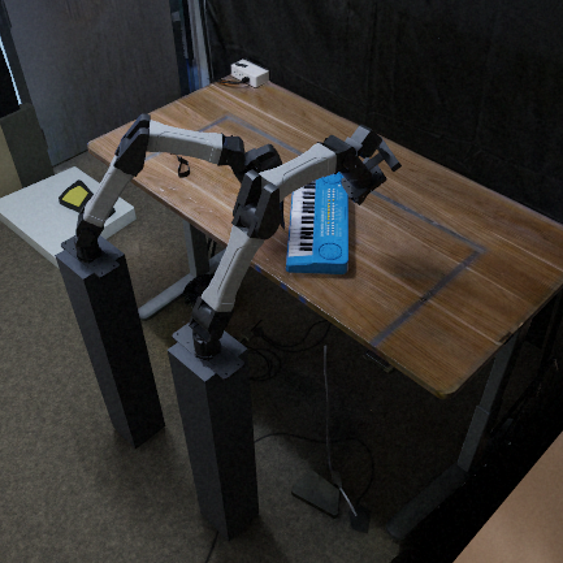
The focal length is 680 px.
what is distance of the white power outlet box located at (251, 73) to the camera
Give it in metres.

Around 2.54 metres.

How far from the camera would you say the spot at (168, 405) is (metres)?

Around 2.59 metres.

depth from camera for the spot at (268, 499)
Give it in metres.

Around 2.30 metres.

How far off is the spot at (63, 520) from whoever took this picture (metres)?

Around 2.25 metres.

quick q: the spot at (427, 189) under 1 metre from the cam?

No.

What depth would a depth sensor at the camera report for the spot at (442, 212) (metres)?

Around 2.02 metres.

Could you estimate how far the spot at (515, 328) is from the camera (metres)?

Around 1.70 metres.

